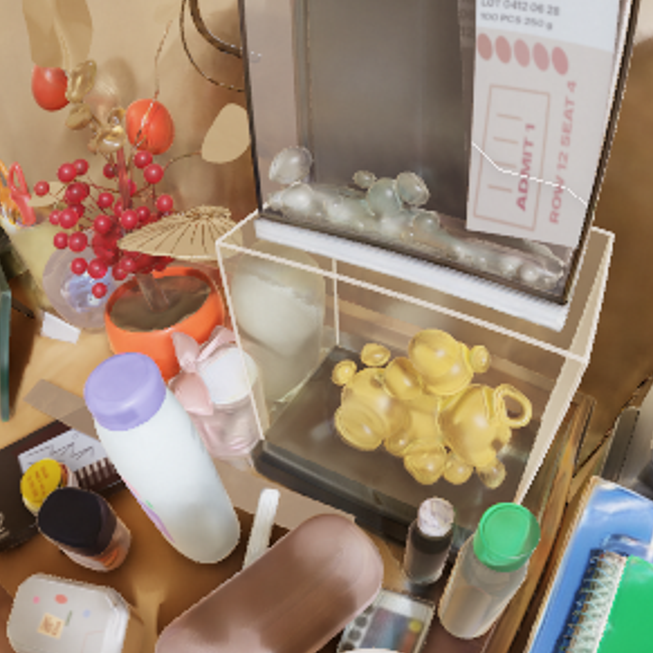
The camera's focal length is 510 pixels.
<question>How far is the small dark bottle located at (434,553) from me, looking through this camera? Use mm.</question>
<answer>268 millimeters</answer>
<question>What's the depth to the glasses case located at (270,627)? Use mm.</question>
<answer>253 millimeters</answer>
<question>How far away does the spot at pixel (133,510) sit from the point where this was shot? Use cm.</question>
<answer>36.3 centimeters</answer>
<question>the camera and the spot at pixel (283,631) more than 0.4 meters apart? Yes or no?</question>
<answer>no</answer>
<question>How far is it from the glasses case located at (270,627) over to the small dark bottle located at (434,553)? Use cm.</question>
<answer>10.5 centimeters</answer>
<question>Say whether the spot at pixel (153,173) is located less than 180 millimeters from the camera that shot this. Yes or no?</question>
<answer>no</answer>
